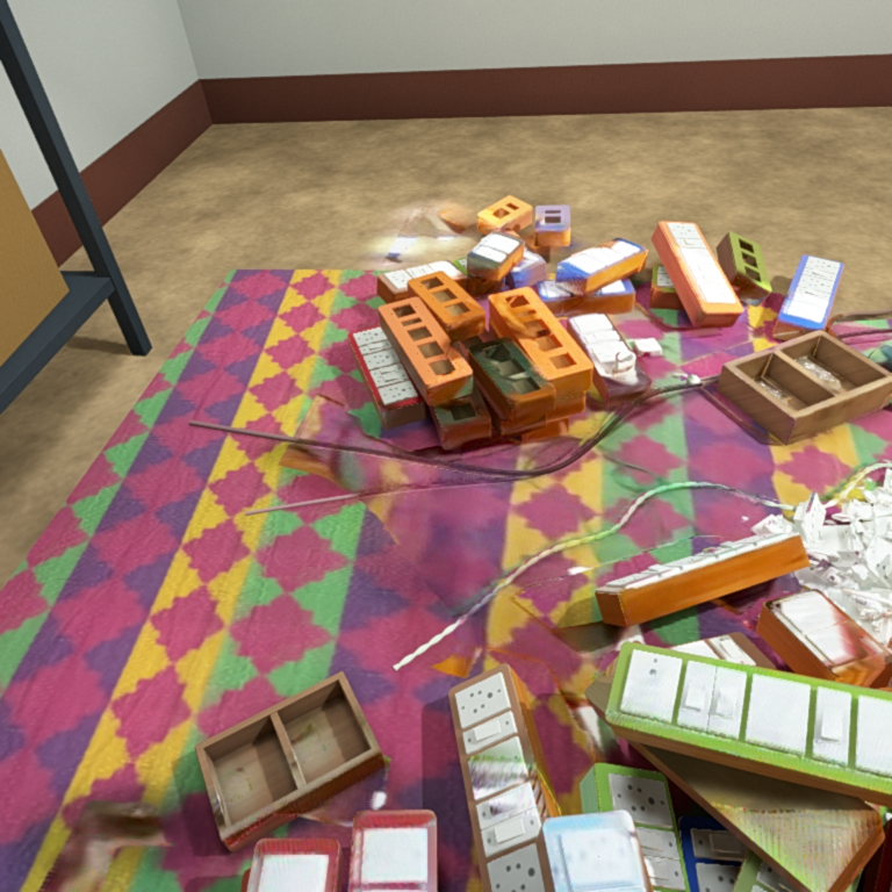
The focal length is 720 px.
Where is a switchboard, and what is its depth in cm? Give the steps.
Pixel: (649, 594)
Edges: (599, 610), (803, 542)
Apparent span = sqrt((803 - 599)^2 + (610 - 542)^2) = 215 px
Physical span: about 25.4 cm
Distance = focal length * physical span / apparent span = 720 * 25.4 / 215 = 85.1 cm
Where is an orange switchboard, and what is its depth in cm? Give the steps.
Pixel: (711, 285)
Edges: (673, 285), (717, 263)
Apparent span = sqrt((717 - 673)^2 + (285 - 263)^2) = 49 px
Physical span: about 9.0 cm
Distance = focal length * physical span / apparent span = 720 * 9.0 / 49 = 132.2 cm
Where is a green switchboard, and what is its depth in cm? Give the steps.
Pixel: (742, 723)
Edges: (745, 771), (769, 669)
Apparent span = sqrt((769 - 745)^2 + (771 - 669)^2) = 105 px
Physical span: about 8.5 cm
Distance = focal length * physical span / apparent span = 720 * 8.5 / 105 = 58.3 cm
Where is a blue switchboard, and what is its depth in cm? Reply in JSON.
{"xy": [819, 287], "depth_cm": 129.3}
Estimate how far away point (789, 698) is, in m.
0.574
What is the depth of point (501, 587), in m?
0.913
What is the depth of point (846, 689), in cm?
56.8
